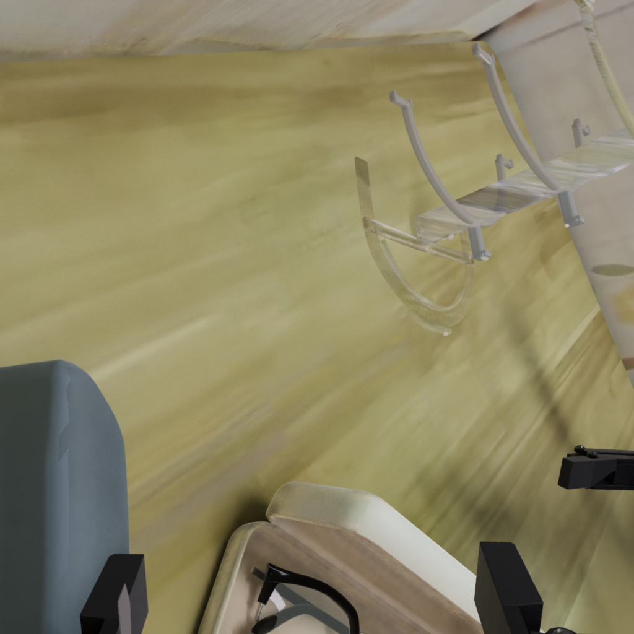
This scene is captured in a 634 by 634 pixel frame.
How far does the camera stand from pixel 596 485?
395 mm

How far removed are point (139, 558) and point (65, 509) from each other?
0.128 feet

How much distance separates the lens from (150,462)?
1.005 feet

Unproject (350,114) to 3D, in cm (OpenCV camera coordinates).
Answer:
(2.3, -14.0, 50.6)

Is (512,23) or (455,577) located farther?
(512,23)

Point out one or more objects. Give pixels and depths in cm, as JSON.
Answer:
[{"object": "clear display rack", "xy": [452, 215], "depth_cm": 50.1}]

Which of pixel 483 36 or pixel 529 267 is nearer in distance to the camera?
pixel 529 267

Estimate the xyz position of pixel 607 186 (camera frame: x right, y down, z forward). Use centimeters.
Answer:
(30.0, -13.4, 75.3)

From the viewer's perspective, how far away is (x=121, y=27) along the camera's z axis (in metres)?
0.34

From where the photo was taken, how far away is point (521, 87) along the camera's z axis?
2.598ft

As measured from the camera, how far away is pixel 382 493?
0.42 meters

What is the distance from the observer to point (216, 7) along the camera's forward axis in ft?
1.20

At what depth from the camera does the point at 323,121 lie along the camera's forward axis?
47.8cm

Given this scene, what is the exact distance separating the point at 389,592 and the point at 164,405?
0.503 feet

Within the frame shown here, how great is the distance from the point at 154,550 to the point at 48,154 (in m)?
0.17

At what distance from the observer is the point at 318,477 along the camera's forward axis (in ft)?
1.25

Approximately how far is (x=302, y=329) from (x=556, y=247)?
42.0 cm

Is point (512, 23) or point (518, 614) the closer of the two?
point (518, 614)
